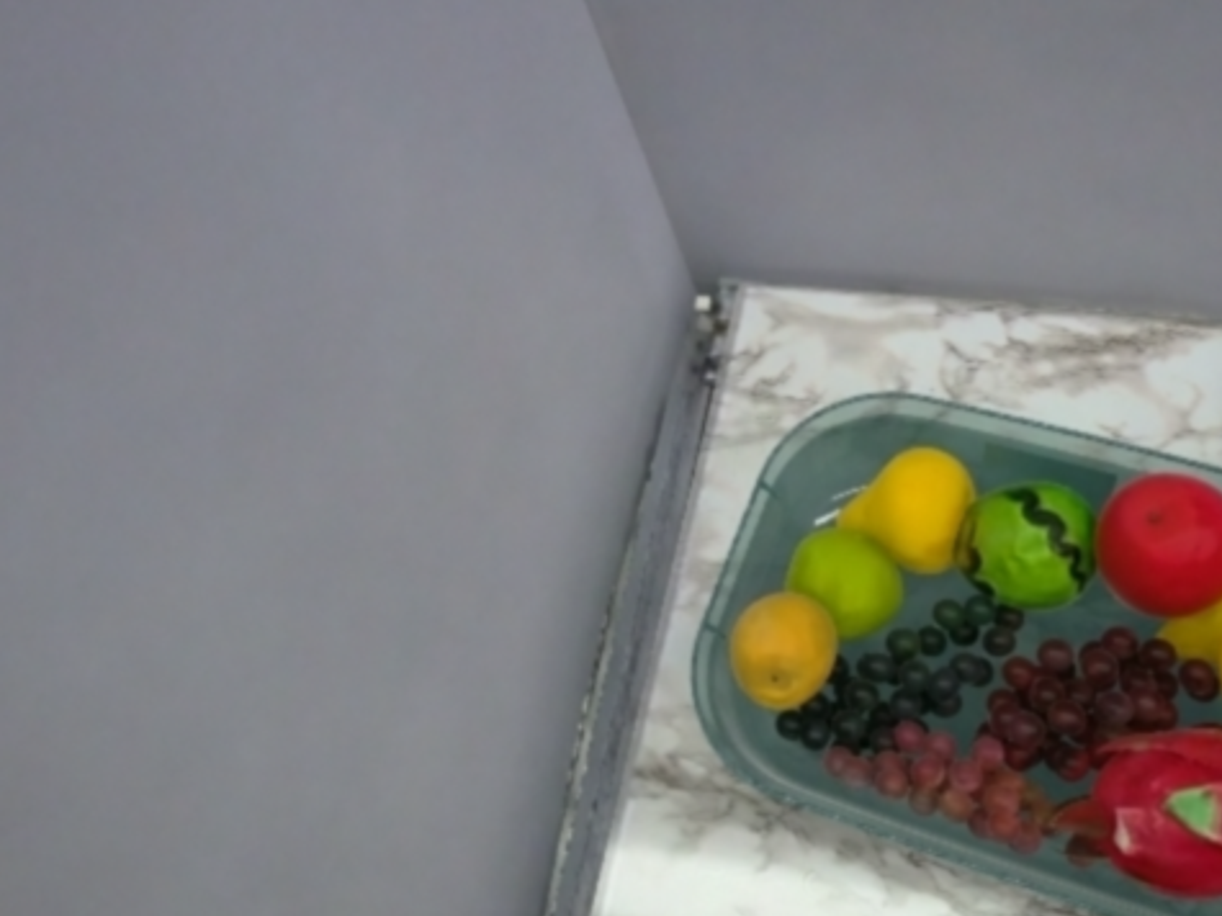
(1) How far is the pink grapes @ [935, 788] from me, looking through this camera in cm?
Solution: ~63.1 cm
(2) The red dragon fruit @ [1187, 824] — depth in cm?
Solution: ~57.0 cm
(3) how far away is the yellow-orange fruit @ [783, 672] from the dark red grapes @ [1148, 711]
Give it in cm.
Solution: ~19.5 cm
(4) Would the yellow-orange fruit @ [783, 672] go between two walls 5 cm apart? (yes/no)
Solution: no
